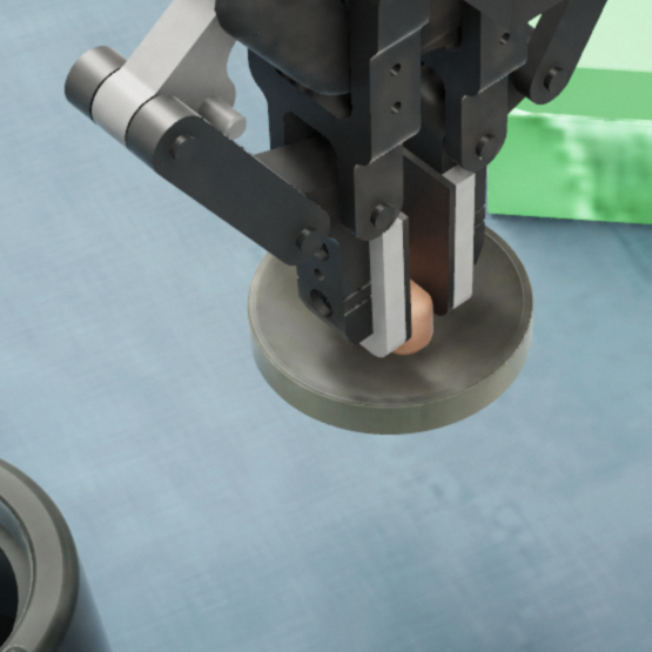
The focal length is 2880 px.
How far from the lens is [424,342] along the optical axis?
579 millimetres

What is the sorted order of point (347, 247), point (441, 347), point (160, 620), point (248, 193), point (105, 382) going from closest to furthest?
point (248, 193)
point (347, 247)
point (441, 347)
point (160, 620)
point (105, 382)

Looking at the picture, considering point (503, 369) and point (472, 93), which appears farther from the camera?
point (503, 369)

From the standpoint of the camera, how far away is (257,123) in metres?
0.760

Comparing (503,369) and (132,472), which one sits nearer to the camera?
(503,369)

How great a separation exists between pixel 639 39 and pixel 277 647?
6.89 inches

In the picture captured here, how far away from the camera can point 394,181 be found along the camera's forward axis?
1.748 ft

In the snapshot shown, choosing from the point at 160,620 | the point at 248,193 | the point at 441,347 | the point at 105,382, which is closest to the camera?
the point at 248,193

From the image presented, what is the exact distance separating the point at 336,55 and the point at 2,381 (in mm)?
225

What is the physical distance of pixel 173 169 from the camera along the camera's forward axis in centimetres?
48.5

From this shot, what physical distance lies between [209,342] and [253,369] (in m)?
0.014

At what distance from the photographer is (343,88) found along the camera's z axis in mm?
509

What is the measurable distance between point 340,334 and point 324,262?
0.021m

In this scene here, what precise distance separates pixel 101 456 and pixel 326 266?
149 millimetres

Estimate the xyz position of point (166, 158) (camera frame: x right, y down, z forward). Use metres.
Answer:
(-0.027, -0.028, 0.482)

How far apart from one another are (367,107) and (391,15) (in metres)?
0.022

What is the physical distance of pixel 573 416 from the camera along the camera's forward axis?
0.688 m

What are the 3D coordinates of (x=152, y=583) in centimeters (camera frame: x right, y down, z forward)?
(-4.0, 5.9, 65.8)

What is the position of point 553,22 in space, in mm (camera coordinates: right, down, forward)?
(43, -57, 542)

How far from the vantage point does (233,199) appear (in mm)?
501

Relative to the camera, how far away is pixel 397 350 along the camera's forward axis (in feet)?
1.895

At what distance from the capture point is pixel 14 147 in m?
0.757

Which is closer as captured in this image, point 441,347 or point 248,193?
point 248,193
